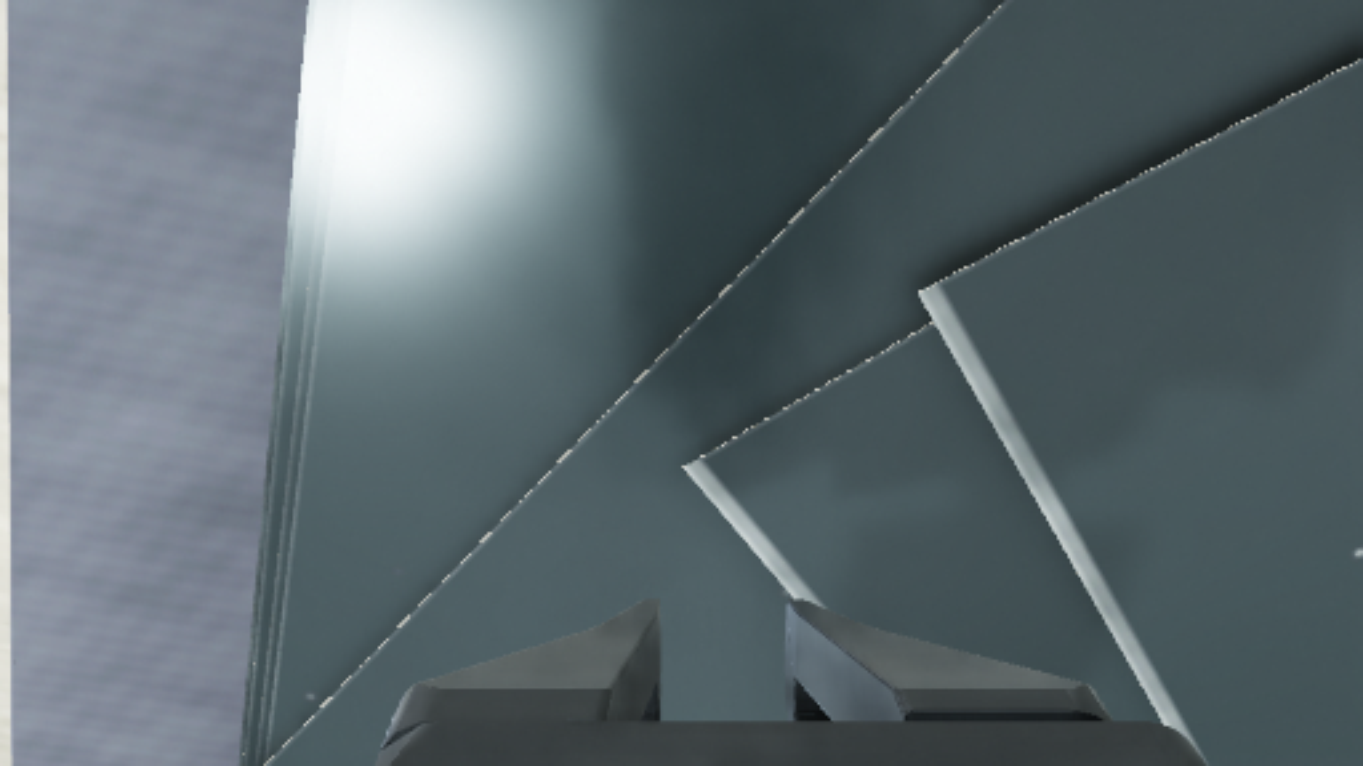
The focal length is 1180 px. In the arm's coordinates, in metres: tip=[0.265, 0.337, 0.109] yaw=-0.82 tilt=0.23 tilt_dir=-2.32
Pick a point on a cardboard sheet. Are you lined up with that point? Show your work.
Cardboard sheet: pixel (323, 51)
Going straight down, the gripper lands at: (714, 502)
Offset right in the image ≈ -0.059 m
Offset up in the image ≈ 0.080 m
Image right, in the arm's axes = (cos(yaw), sin(yaw)) = (cos(-0.82), sin(-0.82)) = (0.682, -0.731)
Image up, in the arm's axes = (-sin(yaw), cos(yaw)) = (0.731, 0.682)
Move = offset right · image right + offset up · image up = -0.059 · (0.682, -0.731) + 0.080 · (0.731, 0.682) = (0.018, 0.098) m
New position = tip + move = (0.265, 0.337) + (0.018, 0.098) = (0.283, 0.435) m
Length of the move = √(0.018² + 0.098²) = 0.100 m
Lined up (within 0.02 m)? 0.100 ≥ 0.02, so no
